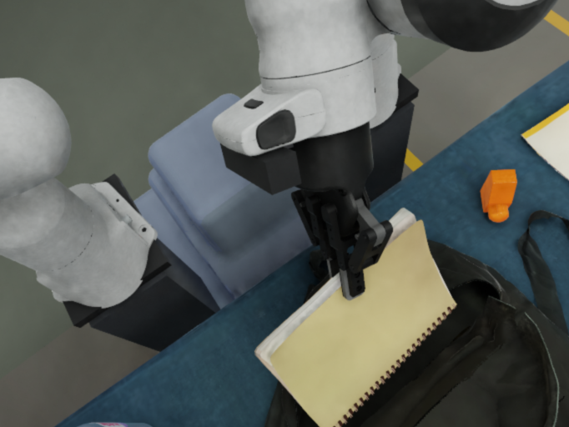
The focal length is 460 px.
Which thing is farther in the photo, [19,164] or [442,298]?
[442,298]

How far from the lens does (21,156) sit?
39.6 cm

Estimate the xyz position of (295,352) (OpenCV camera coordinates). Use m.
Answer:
(0.011, 0.133, 0.438)

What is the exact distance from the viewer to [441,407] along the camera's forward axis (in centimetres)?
46.9

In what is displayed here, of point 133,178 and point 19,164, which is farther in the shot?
point 133,178

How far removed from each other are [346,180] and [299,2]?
13.6cm

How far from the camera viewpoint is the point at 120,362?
1480mm

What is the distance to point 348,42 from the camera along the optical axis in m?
0.329

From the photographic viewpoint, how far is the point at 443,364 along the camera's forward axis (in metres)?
0.517

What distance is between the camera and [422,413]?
474 mm

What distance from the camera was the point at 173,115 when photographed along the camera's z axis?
1866 millimetres

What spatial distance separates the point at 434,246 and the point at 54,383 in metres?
1.367

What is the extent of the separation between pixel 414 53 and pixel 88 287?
5.176ft

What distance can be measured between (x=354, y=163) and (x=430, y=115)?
1437 millimetres

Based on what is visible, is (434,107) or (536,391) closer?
(536,391)

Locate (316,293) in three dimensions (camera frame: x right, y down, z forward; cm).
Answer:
(3.1, 7.9, 45.0)

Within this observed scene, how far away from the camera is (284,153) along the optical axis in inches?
13.10
